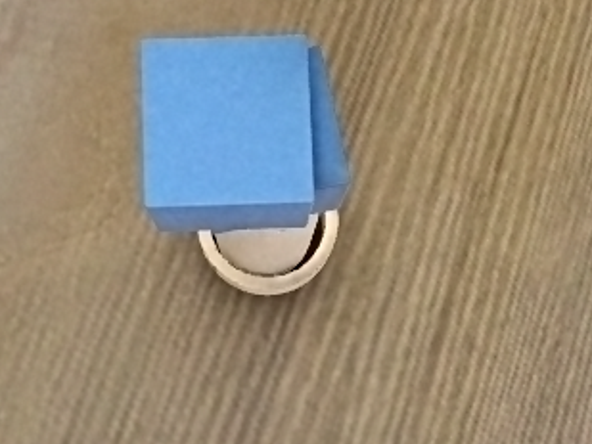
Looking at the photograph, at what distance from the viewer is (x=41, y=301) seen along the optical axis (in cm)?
31.4

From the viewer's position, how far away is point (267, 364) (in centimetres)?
31.3

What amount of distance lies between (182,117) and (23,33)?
0.562 feet

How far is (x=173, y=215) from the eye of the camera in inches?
7.17

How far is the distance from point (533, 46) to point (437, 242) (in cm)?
7.2

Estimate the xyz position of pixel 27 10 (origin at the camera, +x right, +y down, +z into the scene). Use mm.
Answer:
(-87, -69, 330)

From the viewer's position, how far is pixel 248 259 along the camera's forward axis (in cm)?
27.8

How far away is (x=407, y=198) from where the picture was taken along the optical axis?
0.324 metres

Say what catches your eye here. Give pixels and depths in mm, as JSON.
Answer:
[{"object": "wooden ring", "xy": [328, 226], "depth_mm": 305}, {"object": "blue cube", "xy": [248, 111], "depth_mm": 178}]

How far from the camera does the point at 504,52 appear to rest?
33.4 cm

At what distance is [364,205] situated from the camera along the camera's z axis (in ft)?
1.060

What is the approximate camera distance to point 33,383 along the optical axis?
0.309 metres

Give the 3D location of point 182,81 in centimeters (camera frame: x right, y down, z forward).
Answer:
(-2.0, -2.5, 17.8)

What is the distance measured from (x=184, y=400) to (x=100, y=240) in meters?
0.057
